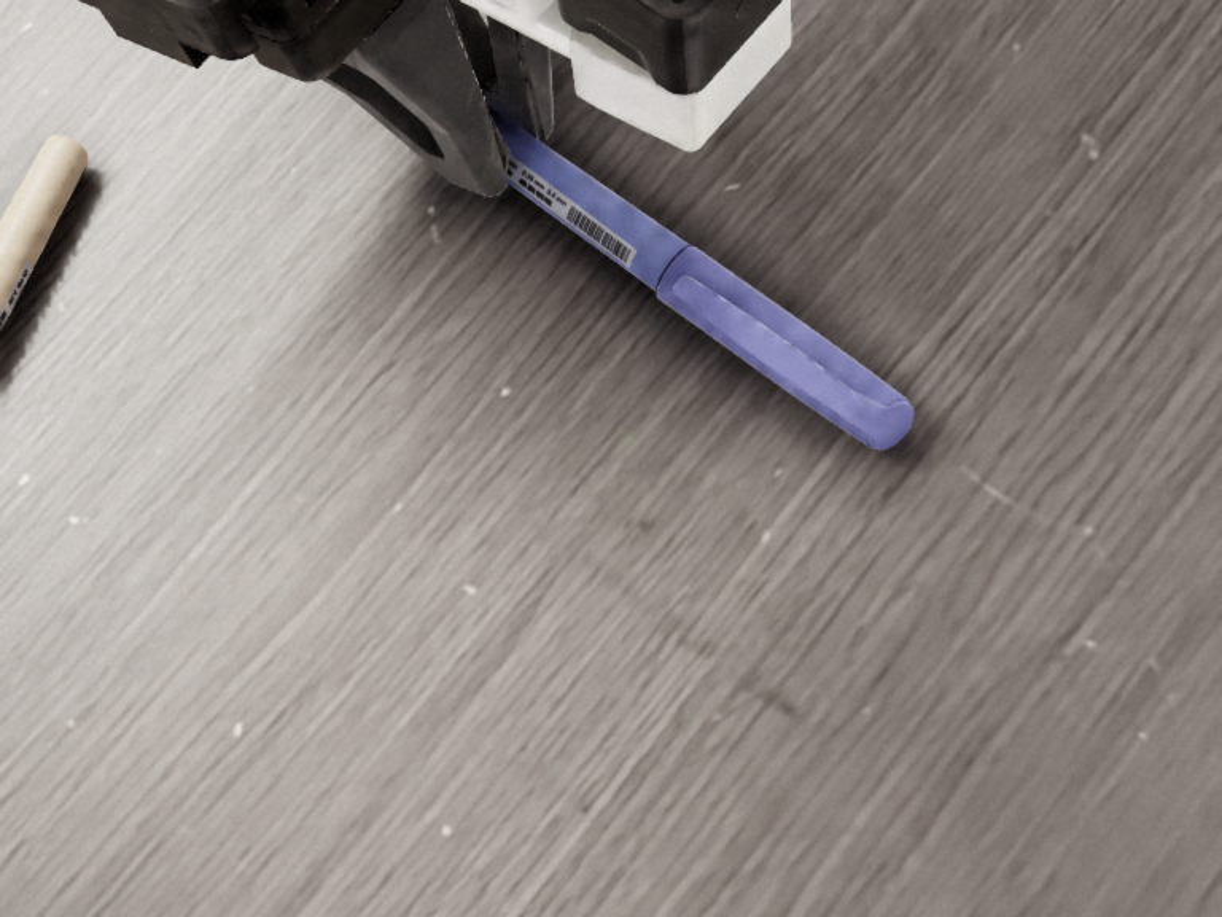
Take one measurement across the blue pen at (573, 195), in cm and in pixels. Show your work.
Physical span ~ 1.1 cm
Opposite edges: (556, 219), (589, 175)
Span in pixels = sqrt((589 - 556)**2 + (219 - 175)**2) = 55 px
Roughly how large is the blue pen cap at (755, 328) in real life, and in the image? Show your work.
Physical span ~ 6.0 cm
Opposite edges: (666, 265), (905, 435)
Span in pixels = sqrt((905 - 666)**2 + (435 - 265)**2) = 293 px
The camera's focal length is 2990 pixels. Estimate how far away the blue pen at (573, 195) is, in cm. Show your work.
Distance from the camera = focal length * physical span / span in pixels = 2990 * 1.1 / 55 = 59.8 cm
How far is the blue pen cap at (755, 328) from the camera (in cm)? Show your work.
Distance from the camera = focal length * physical span / span in pixels = 2990 * 6.0 / 293 = 61.2 cm
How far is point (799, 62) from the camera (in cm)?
64.7
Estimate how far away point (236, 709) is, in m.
0.594
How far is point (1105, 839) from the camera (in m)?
0.574
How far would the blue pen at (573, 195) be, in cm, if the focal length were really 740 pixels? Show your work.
Distance from the camera = focal length * physical span / span in pixels = 740 * 1.1 / 55 = 14.8 cm
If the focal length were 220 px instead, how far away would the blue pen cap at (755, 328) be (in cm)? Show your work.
Distance from the camera = focal length * physical span / span in pixels = 220 * 6.0 / 293 = 4.5 cm
